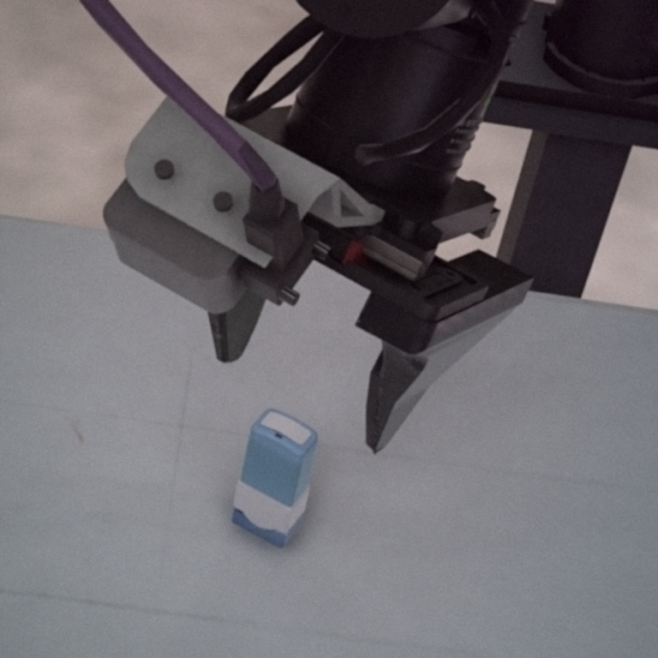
Question: Between point column 148, row 174 and point column 60, row 577, what's closest to the camera? Answer in a sentence.
Answer: When point column 148, row 174 and point column 60, row 577 are compared by distance to the camera, the closer is point column 148, row 174.

Question: Based on this photo, what's the distance between the blue white block @ column 267, row 534 and point column 41, row 620? Answer in a sentence.
Answer: The straight-line distance between the blue white block @ column 267, row 534 and point column 41, row 620 is 3.6 in.

Question: I want to know how far point column 409, row 331 is from point column 60, row 577. Answer in a sentence.
Answer: The real-world distance between point column 409, row 331 and point column 60, row 577 is approximately 8.1 in.

